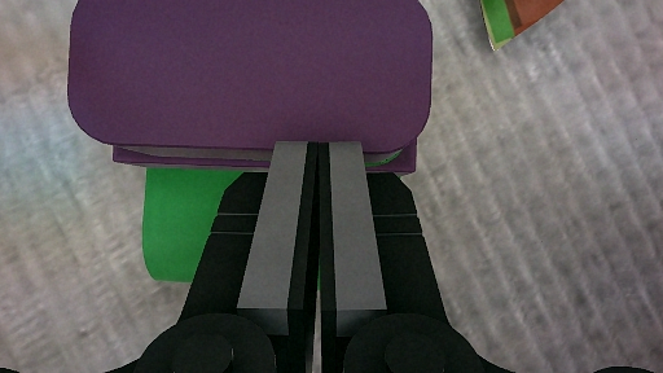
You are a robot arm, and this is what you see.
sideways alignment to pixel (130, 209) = 2.5 inches left
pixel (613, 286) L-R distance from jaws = 3.6 inches right
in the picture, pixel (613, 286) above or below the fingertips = Below
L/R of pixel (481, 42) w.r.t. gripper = Right
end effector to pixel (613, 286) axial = 1.9 inches
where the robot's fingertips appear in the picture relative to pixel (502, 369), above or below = Above
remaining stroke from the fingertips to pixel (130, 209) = 2.5 inches
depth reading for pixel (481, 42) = 6.3 inches
